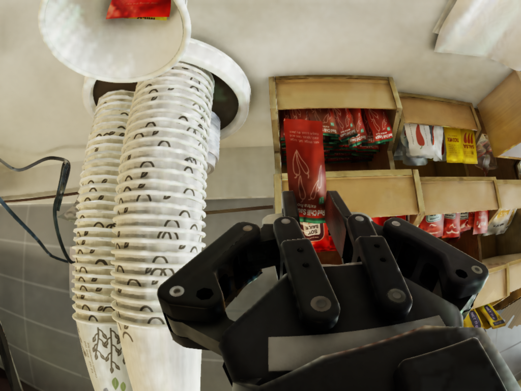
The lateral offset of the condiment sachet @ (486, 310) from the gripper fingertips is 27.0 cm right.
From the look of it, the condiment sachet @ (486, 310) is 23.4 cm from the camera.
